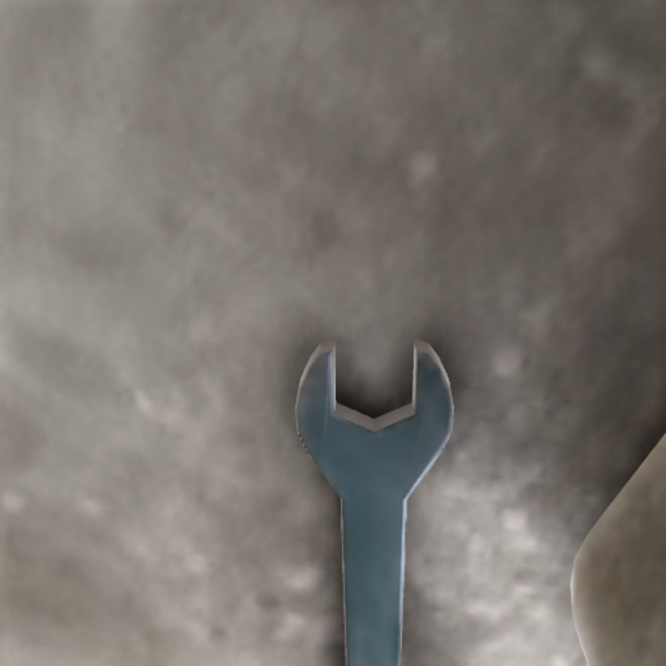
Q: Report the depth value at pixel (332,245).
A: Approximately 7.7 centimetres
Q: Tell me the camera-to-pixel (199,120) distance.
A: Approximately 7.2 centimetres
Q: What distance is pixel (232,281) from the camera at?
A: Approximately 7.9 centimetres
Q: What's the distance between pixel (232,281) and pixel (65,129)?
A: Approximately 2.1 centimetres
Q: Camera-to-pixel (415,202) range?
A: Approximately 7.5 centimetres
